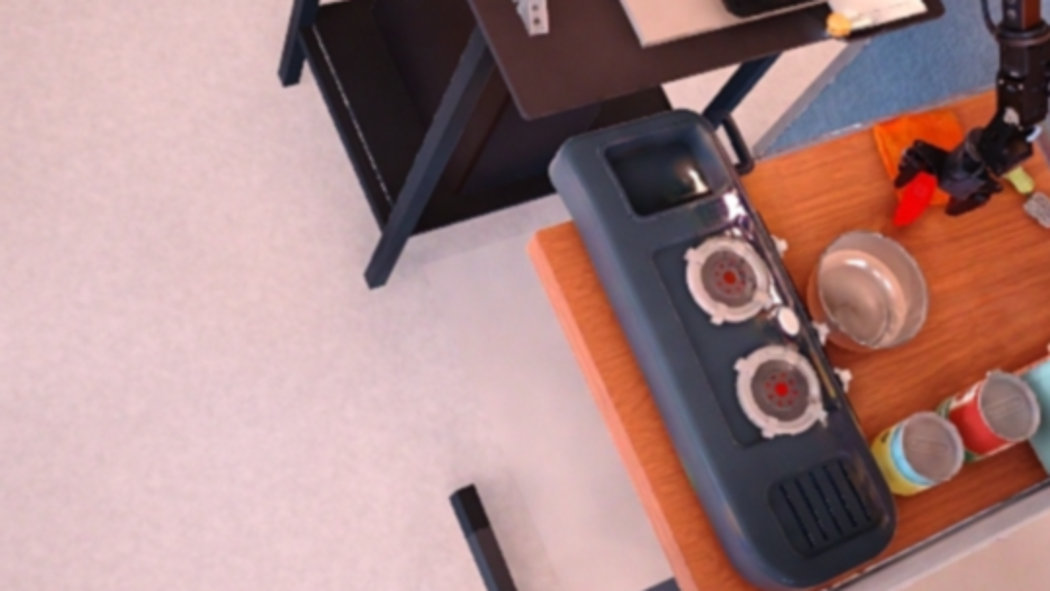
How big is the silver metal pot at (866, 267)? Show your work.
Real size ≈ 11.9 cm
Edges: (868, 231), (868, 351)
Apparent size = 351 − 231 = 120 px
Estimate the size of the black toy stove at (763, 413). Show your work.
Real size ≈ 45.0 cm
Edges: (630, 121), (839, 577)
Apparent size = √((839 − 630)² + (577 − 121)²) = 502 px
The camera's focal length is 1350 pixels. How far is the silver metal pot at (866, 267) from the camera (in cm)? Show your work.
Depth = focal length × real size ÷ apparent size = 1350 × 11.9 ÷ 120 = 133.9 cm
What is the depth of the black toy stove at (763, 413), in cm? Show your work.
Depth = focal length × real size ÷ apparent size = 1350 × 45.0 ÷ 502 = 121.0 cm
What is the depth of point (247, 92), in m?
1.96
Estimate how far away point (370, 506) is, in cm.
181.6
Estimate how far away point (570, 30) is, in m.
1.32
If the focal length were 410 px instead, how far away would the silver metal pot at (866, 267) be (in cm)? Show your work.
Depth = focal length × real size ÷ apparent size = 410 × 11.9 ÷ 120 = 40.7 cm
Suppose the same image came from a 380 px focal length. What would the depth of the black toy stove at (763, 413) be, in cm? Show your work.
Depth = focal length × real size ÷ apparent size = 380 × 45.0 ÷ 502 = 34.1 cm
